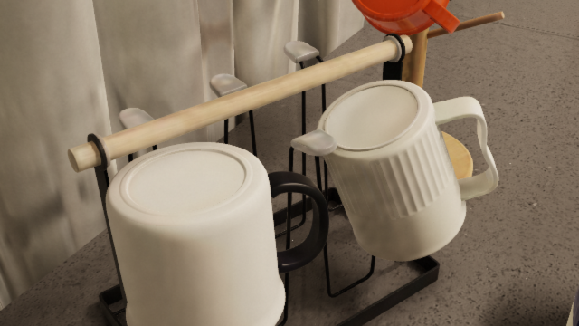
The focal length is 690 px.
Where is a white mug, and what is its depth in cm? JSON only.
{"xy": [170, 254], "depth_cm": 33.8}
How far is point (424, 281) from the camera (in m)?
0.523
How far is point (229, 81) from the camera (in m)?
0.470
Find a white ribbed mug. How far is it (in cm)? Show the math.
Location: (417, 203)
Opposite edges: (382, 80), (446, 244)
Size in the image = sqrt((446 - 382)^2 + (244 - 80)^2) = 176 px
Physical size: about 11.7 cm
Depth = focal length * physical size / size in the image = 690 * 11.7 / 176 = 45.9 cm
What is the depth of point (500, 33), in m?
0.926
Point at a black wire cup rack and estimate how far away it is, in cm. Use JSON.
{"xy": [84, 158], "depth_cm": 36.4}
